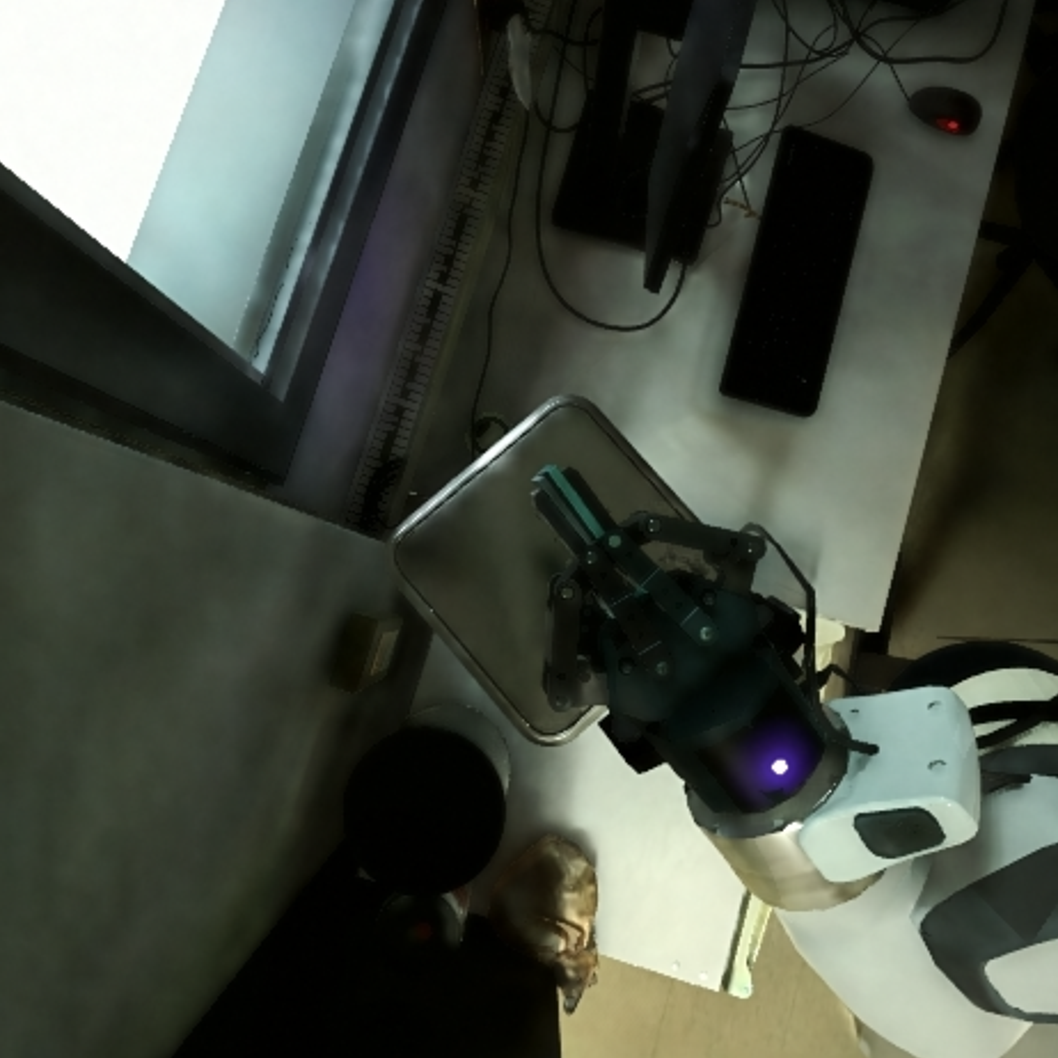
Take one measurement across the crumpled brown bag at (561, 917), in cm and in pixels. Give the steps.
Actual size ≈ 15.0 cm
Endpoints: (513, 862), (597, 958)
Size in pixels = √((597 - 513)² + (958 - 862)²) = 128 px
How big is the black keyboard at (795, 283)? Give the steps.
Actual size ≈ 44.4 cm
Endpoints: (765, 407), (830, 140)
Size in pixels = √((830 - 765)² + (407 - 140)²) = 275 px
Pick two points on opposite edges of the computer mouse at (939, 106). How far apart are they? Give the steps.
Actual size ≈ 11.3 cm
Endpoints: (909, 97), (979, 120)
Size in pixels = √((979 - 909)² + (120 - 97)²) = 74 px
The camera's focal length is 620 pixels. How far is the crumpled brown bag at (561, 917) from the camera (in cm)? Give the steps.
Depth = focal length × actual size / size in pixels = 620 × 15.0 / 128 = 72.7 cm
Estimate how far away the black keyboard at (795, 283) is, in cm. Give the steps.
Depth = focal length × actual size / size in pixels = 620 × 44.4 / 275 = 100.1 cm
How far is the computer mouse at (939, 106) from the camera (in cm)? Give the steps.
Depth = focal length × actual size / size in pixels = 620 × 11.3 / 74 = 94.7 cm
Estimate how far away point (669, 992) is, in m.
1.54
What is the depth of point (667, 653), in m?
0.27
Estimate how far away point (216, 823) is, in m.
0.45
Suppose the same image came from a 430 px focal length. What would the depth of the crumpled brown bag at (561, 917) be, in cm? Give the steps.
Depth = focal length × actual size / size in pixels = 430 × 15.0 / 128 = 50.4 cm
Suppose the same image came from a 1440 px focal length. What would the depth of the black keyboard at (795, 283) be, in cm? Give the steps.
Depth = focal length × actual size / size in pixels = 1440 × 44.4 / 275 = 232.5 cm
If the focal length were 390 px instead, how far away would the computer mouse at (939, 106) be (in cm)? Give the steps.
Depth = focal length × actual size / size in pixels = 390 × 11.3 / 74 = 59.6 cm
